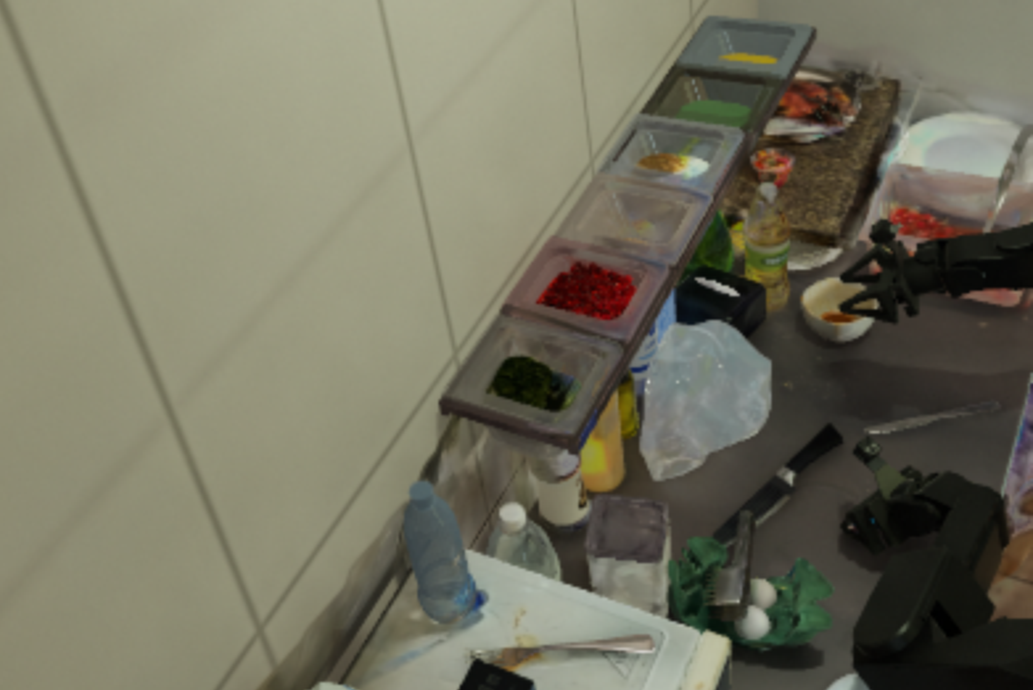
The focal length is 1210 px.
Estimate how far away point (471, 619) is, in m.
1.426
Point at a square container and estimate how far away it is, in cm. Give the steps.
Position in the image: (632, 519)
Edge pixels: (589, 523), (665, 532)
Apparent size = √((665 - 589)² + (532 - 523)²) = 77 px
Real size ≈ 10.4 cm
Depth = focal length · real size / apparent size = 1210 · 10.4 / 77 = 163.4 cm
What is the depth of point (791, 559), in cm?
174.2
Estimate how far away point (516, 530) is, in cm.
150.1
